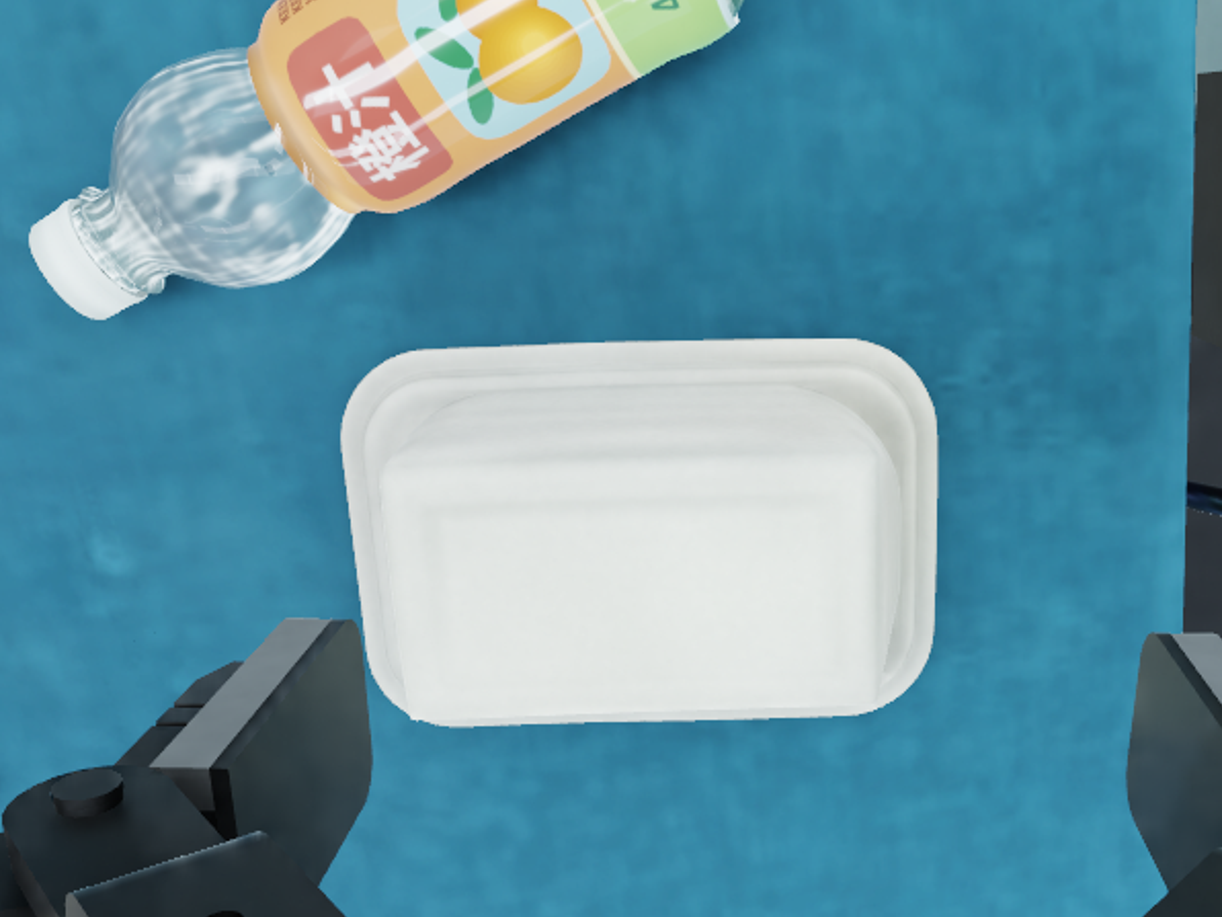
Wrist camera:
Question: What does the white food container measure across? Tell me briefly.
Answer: It's about 4.5 inches across.

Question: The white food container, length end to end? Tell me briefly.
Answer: Best guess, 7.4 inches.

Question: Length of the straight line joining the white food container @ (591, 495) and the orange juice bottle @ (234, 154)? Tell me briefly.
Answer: About 4.9 inches.

